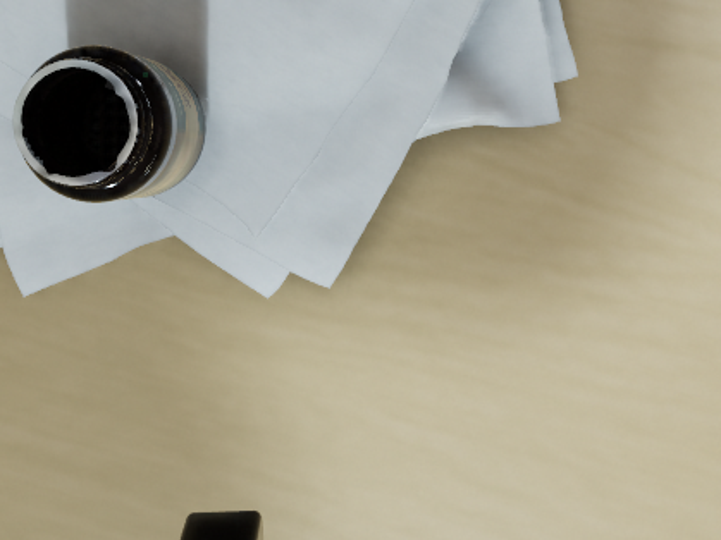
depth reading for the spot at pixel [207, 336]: 21.5 in
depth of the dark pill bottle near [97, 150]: 20.8 in
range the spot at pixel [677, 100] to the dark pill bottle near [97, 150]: 7.6 in
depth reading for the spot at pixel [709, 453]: 21.2 in
